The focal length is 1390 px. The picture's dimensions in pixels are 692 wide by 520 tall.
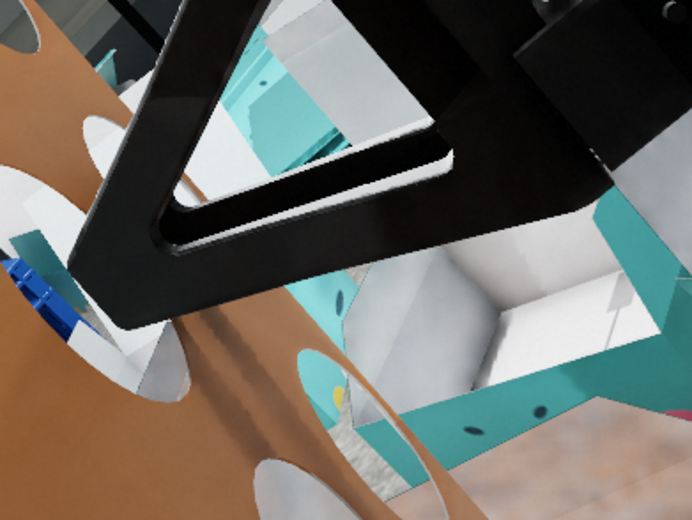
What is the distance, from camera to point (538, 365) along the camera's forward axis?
2.562 feet

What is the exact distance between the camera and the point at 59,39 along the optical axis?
0.878ft

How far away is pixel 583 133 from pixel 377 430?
22.24 inches

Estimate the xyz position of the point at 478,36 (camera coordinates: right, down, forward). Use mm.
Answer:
(17, -29, 181)

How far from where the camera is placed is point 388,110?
2.558 feet

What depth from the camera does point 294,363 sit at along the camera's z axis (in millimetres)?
251

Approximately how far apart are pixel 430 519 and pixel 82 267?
1.234 ft

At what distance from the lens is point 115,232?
209 millimetres

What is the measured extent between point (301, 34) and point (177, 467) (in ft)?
1.983

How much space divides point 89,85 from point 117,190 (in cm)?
6.3

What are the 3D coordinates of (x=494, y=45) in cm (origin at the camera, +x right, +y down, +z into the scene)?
(1.9, -2.8, 18.1)

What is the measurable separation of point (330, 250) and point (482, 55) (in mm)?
38

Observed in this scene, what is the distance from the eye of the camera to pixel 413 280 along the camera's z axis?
0.802 m

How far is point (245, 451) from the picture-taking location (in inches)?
7.94

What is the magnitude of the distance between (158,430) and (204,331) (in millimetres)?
43

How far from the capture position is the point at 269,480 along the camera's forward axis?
1.769ft

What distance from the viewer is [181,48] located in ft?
0.643

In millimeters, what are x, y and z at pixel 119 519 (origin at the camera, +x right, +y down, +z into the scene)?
(-26, 29, 156)
